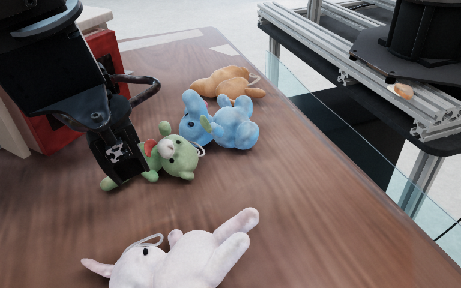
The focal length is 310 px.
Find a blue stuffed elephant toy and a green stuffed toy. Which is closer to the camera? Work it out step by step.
Blue stuffed elephant toy: at (238, 122), depth ~ 28.1 cm
Green stuffed toy: at (166, 156), depth ~ 24.5 cm
Depths: 24.5 < 28.1
Answer: green stuffed toy
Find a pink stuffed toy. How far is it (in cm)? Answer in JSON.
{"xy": [194, 254], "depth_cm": 17.1}
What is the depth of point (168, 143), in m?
0.246
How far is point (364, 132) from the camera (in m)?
0.670
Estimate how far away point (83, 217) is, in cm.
23.7
